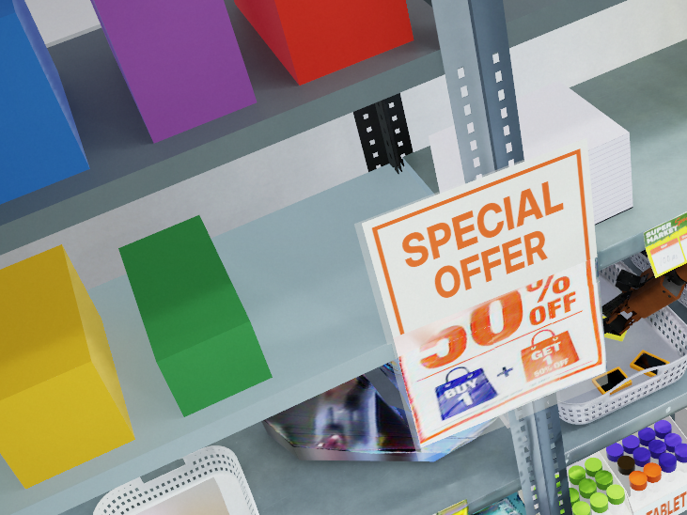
Query: is the white offer poster near column 475, row 343 further away than 2.4 metres from cam
Result: no
Query: is point column 673, row 495 further away than 1 metre from cam
Result: yes
Query: is point column 460, row 220 further away than 0.86 metres from cam
Result: yes
Query: is point column 647, row 353 further away than 1 metre from cam
Result: yes
Query: is point column 488, row 343 further away than 3 metres from cam
Result: no
Query: is point column 670, row 507 further away than 0.8 metres from cam
Result: yes
